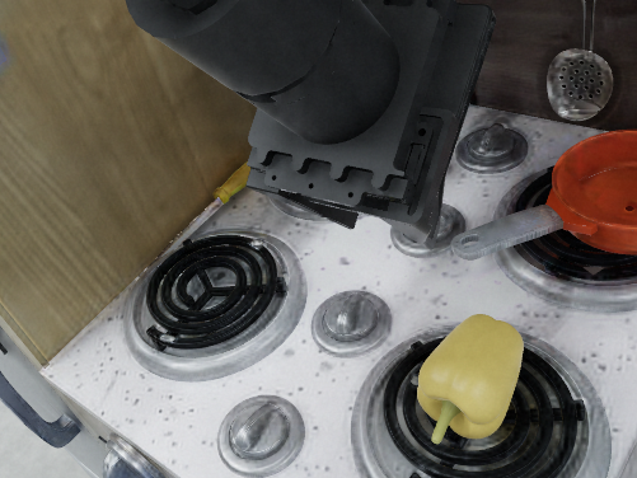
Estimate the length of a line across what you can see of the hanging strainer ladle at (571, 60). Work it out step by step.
Real size: about 3.5 cm
Edges: (553, 60), (605, 60)
Size in the image = 605 - 553 = 52 px
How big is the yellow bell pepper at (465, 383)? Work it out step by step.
Real size: about 6.1 cm
Edges: (451, 427), (488, 315)
Size in the image = sqrt((488 - 451)^2 + (427 - 315)^2) = 118 px
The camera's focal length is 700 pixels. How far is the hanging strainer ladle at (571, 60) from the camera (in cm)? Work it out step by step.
Distance from the camera = focal length * real size / size in the image = 700 * 3.5 / 52 = 47.1 cm
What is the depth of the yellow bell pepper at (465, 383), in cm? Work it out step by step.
Distance from the camera = focal length * real size / size in the image = 700 * 6.1 / 118 = 36.2 cm
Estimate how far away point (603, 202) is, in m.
0.444
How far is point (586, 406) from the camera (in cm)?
36.5
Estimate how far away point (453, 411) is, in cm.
34.6
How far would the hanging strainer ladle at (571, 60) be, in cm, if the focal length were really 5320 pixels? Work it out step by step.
Distance from the camera = focal length * real size / size in the image = 5320 * 3.5 / 52 = 358.1 cm
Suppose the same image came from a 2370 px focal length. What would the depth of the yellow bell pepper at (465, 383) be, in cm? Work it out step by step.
Distance from the camera = focal length * real size / size in the image = 2370 * 6.1 / 118 = 122.5 cm
